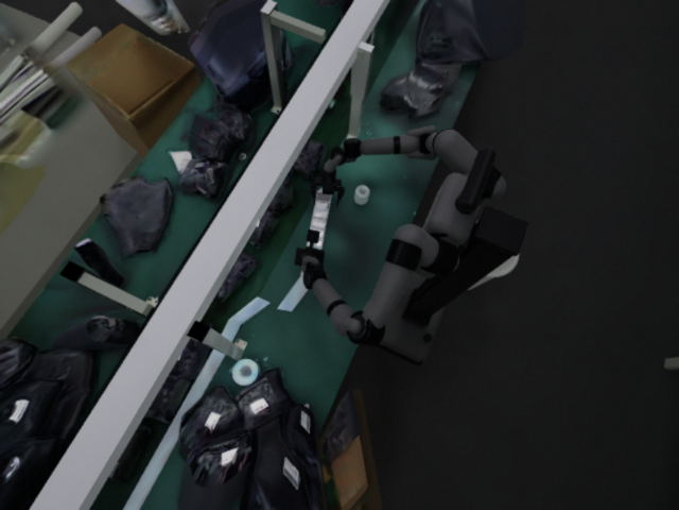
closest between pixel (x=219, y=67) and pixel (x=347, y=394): pixel (x=347, y=394)
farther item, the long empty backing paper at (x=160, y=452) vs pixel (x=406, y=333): pixel (x=406, y=333)
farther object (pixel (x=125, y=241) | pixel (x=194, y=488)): pixel (x=125, y=241)
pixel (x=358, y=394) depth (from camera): 1.45 m
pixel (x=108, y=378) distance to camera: 1.37 m
